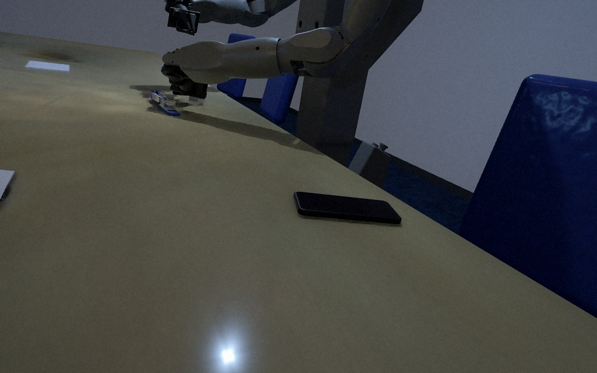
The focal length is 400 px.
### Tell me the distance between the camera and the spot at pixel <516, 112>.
It's 103.4cm away.

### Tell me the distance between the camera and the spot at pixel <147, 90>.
It's 140.2cm away.

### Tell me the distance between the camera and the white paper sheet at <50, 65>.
It's 160.5cm away.

